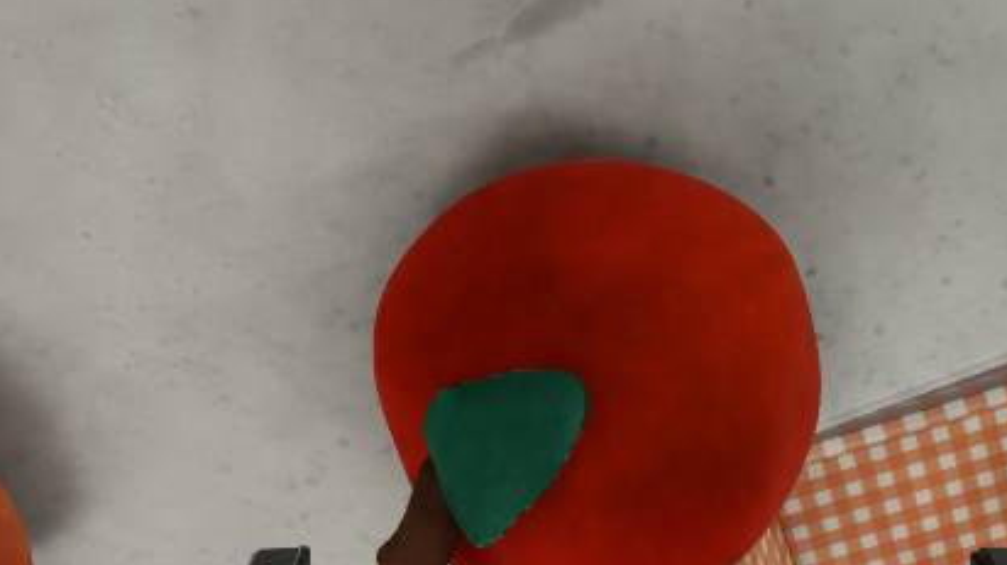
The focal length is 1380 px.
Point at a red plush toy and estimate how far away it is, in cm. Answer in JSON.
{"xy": [597, 341], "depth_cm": 20.8}
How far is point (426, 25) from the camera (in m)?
0.262
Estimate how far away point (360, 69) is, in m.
0.264
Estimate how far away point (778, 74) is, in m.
0.267
